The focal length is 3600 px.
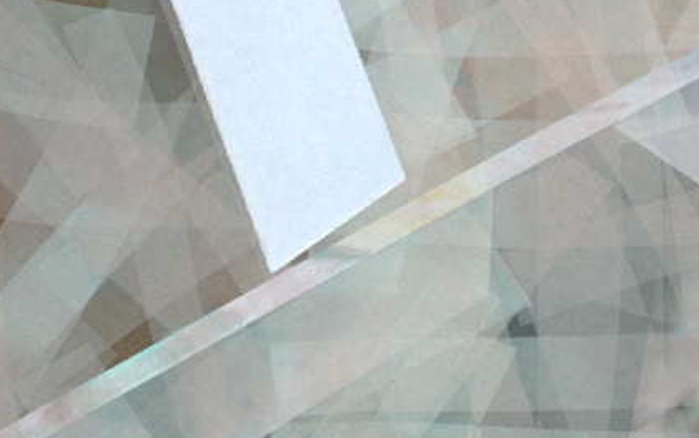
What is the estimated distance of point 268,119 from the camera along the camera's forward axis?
0.721 m

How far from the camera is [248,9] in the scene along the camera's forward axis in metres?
0.730

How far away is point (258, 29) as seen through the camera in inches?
28.67

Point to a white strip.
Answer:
(288, 134)

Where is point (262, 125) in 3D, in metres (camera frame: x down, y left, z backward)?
(-0.019, 0.018, -0.721)

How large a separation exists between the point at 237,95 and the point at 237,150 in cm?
1.2

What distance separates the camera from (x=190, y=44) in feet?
2.386

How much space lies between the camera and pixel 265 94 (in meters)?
0.723

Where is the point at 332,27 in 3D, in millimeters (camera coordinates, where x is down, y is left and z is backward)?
(-39, 4, -728)

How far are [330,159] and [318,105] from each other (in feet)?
0.039

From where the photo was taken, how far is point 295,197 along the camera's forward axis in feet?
2.345

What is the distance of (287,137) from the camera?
720 millimetres

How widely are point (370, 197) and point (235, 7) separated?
5.0 centimetres

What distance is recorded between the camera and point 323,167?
0.717 meters
